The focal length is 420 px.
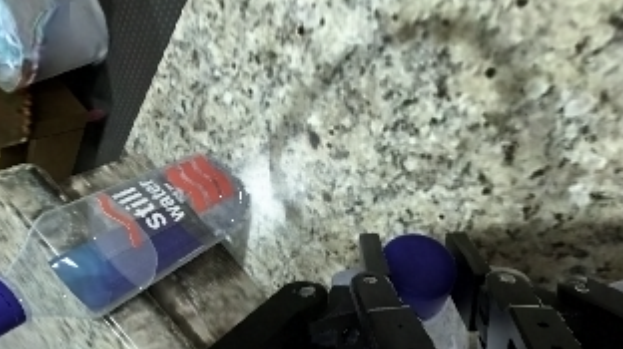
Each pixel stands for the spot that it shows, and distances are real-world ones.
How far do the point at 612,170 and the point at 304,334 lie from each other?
6.86 inches

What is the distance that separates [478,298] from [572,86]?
0.12 m

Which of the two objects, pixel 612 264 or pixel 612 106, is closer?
pixel 612 106

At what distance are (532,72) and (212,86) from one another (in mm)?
218

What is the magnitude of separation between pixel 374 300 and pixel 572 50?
0.517ft

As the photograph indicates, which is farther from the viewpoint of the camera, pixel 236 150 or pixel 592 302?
pixel 236 150

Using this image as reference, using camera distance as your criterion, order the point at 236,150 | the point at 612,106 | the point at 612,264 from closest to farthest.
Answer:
1. the point at 612,106
2. the point at 612,264
3. the point at 236,150

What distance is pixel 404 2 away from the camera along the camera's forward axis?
0.22 m

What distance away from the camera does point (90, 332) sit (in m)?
0.32

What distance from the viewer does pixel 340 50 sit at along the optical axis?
254 millimetres

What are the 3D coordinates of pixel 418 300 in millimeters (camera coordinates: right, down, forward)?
(37, 44, 139)

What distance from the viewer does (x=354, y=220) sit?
291 mm

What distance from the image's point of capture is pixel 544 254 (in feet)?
0.73

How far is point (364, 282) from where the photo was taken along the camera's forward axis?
117 mm

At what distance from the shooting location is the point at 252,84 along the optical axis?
30.1 cm

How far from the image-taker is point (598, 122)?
0.619ft

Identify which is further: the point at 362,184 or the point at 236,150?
the point at 236,150

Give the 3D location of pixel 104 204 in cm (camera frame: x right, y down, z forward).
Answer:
(-12.5, 1.9, 26.8)

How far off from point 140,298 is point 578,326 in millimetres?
288

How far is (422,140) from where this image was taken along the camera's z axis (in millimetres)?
243

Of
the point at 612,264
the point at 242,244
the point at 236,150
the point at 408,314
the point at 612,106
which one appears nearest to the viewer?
the point at 408,314

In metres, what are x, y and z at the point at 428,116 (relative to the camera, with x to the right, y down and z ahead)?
(0.067, -0.033, 0.236)

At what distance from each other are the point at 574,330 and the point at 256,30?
24.6 cm
